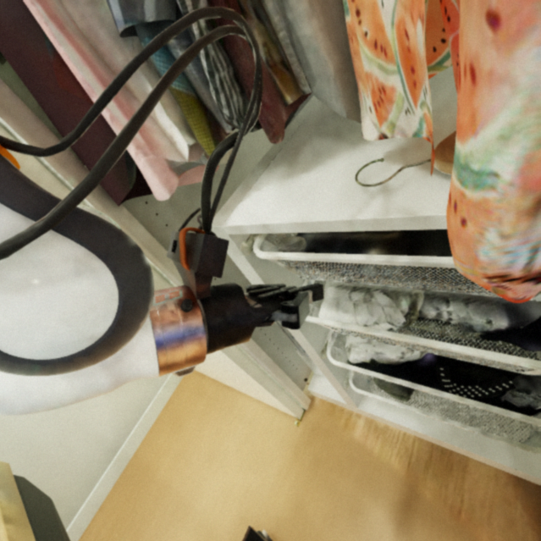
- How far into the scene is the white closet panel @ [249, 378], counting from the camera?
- 86.5 cm
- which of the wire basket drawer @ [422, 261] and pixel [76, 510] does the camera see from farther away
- Pixel [76, 510]
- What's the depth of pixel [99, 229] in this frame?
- 15.9 cm
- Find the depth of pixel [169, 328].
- 26.8 cm
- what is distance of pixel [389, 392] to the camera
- 83.4 cm
